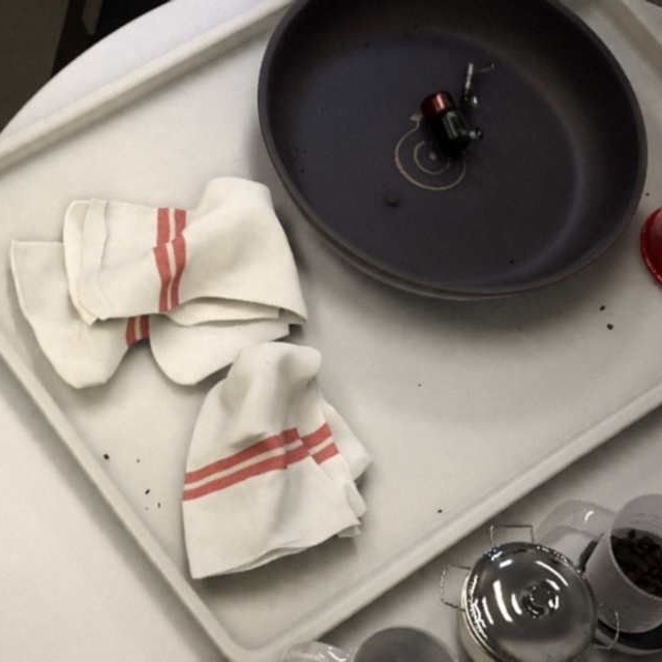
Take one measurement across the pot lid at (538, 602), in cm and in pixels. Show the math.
Real size ≈ 9.5 cm
Edge pixels: (468, 602), (596, 602)
Size in pixels = 596 − 468 = 128 px
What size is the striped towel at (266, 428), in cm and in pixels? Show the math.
Real size ≈ 15.4 cm
Edge pixels: (251, 345), (289, 554)
Size in pixels = √((289 − 251)² + (554 − 345)²) = 212 px
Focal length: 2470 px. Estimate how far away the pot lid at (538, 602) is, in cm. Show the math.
Depth = focal length × real size / size in pixels = 2470 × 9.5 / 128 = 183.3 cm
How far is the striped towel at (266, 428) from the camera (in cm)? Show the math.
Depth = focal length × real size / size in pixels = 2470 × 15.4 / 212 = 179.4 cm
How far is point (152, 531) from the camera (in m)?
1.77
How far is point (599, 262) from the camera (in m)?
1.95
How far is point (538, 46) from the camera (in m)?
2.02
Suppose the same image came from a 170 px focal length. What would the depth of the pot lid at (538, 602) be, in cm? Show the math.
Depth = focal length × real size / size in pixels = 170 × 9.5 / 128 = 12.6 cm
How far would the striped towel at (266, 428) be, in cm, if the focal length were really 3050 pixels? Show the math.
Depth = focal length × real size / size in pixels = 3050 × 15.4 / 212 = 221.6 cm
